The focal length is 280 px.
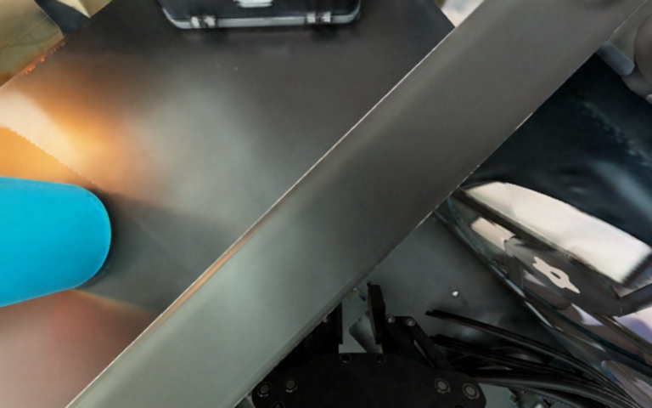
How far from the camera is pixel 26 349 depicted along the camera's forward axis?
22.1 cm

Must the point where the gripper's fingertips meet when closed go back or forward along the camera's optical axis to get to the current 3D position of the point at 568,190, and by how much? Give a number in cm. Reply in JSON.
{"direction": "back", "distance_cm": 10.3}

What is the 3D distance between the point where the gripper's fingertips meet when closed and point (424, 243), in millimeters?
62

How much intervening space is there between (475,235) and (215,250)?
0.613ft

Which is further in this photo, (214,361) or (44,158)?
(44,158)

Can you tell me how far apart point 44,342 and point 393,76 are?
0.35 m

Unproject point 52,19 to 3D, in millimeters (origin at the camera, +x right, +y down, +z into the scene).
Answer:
(-466, -314, 472)

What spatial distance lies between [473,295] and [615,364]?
0.237 ft

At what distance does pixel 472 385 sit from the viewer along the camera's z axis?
0.11 m

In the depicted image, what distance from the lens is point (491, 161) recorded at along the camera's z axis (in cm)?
9.2

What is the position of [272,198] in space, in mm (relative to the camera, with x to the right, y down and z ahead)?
(-42, -4, 221)

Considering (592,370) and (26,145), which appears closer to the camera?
(592,370)

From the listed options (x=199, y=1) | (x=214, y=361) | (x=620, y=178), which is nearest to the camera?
(x=214, y=361)

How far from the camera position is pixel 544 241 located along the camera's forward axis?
10.5 centimetres

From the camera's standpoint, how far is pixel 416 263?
7.66 inches

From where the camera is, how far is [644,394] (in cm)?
15.1

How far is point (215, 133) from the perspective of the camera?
0.23 metres

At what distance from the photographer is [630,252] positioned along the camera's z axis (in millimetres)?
80

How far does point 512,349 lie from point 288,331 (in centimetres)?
20.5

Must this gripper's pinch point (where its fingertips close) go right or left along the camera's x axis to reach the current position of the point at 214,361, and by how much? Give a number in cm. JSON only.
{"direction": "left", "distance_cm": 3.1}

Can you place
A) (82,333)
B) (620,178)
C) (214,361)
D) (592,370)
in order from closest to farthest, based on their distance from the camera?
(214,361) < (620,178) < (592,370) < (82,333)

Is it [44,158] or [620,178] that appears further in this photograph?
[44,158]

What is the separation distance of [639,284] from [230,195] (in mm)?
223

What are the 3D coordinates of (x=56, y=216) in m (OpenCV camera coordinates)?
(-0.173, 0.008, 0.178)

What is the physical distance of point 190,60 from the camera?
0.748ft

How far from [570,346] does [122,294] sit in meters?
0.32

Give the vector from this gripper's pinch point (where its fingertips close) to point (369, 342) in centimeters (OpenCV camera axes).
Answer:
(1.5, 4.8, 3.4)
